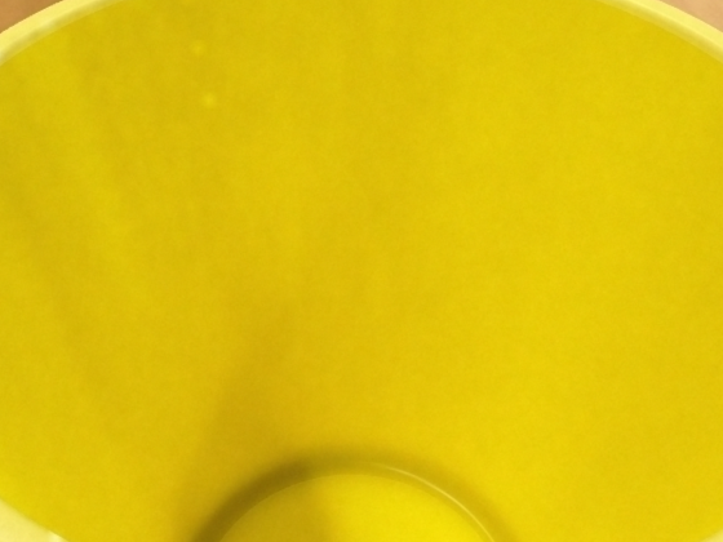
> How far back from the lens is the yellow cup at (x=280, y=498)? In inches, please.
5.4 inches
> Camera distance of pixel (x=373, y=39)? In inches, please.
4.0 inches
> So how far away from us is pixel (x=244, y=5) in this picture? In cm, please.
9.6 centimeters
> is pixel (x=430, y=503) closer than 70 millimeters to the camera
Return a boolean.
False
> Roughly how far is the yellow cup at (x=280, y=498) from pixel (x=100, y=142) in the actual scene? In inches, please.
2.7 inches
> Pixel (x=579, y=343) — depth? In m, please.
0.108 meters
